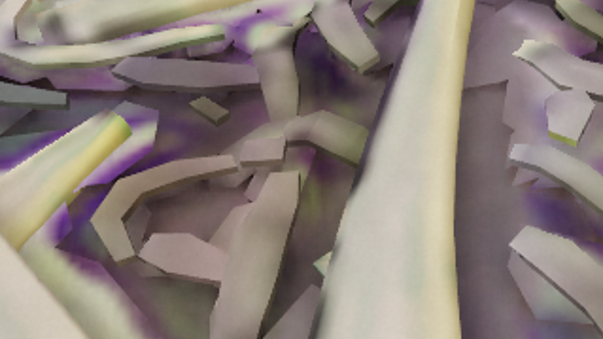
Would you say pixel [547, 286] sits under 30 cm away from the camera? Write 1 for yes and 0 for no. 1
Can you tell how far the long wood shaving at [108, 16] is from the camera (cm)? Approx. 17 cm
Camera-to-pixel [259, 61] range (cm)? Approx. 16 cm
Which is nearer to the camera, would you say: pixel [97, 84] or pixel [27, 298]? Pixel [27, 298]
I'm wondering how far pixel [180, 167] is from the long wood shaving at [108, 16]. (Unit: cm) Approx. 4 cm
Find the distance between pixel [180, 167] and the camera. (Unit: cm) Approx. 14 cm
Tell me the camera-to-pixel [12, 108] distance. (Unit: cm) Approx. 16 cm
